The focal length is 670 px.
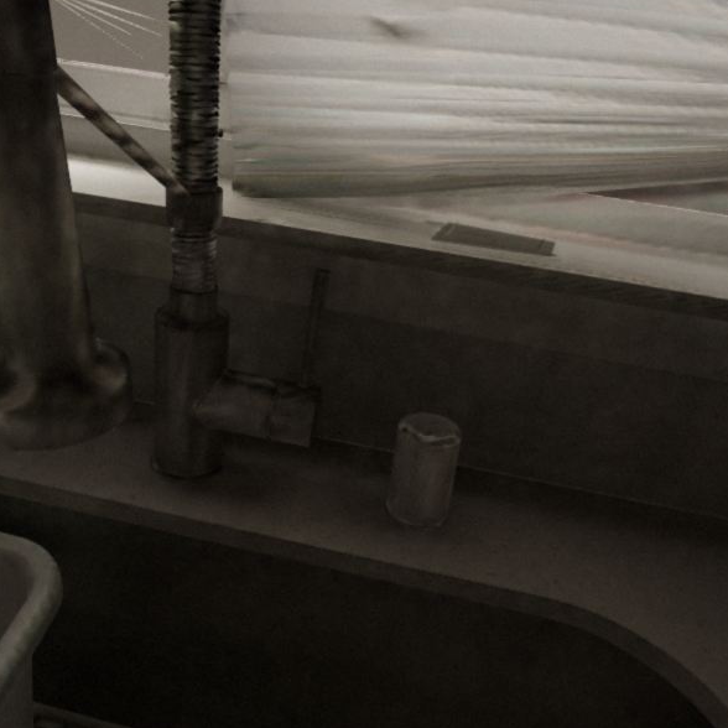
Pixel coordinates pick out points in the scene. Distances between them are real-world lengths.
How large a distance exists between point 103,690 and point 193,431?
241 millimetres

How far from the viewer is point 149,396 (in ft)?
1.797

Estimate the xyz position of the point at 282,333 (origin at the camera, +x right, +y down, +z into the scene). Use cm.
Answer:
(-6.2, -2.3, 50.8)

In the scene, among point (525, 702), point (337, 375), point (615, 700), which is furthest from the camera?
point (337, 375)

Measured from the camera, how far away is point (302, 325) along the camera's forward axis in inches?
19.79

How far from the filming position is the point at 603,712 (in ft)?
1.385

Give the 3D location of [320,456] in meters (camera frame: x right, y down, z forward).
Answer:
(-0.034, 0.071, 0.514)

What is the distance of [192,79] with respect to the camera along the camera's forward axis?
0.359 m

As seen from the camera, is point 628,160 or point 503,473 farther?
point 503,473

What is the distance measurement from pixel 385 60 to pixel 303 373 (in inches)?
8.24

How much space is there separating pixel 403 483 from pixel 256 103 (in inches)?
11.03

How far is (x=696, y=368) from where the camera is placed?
0.472 meters

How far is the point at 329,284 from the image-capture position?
0.487 metres

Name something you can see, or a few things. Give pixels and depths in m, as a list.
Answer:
- tap lever [302,400]: 0.436 m
- faucet [197,337]: 0.415 m
- flat grey rectangle [497,240]: 0.473 m

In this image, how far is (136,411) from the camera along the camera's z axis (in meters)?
0.536

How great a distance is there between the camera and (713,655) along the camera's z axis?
15.25 inches

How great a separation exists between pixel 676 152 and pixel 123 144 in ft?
1.148

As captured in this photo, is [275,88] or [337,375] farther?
[337,375]
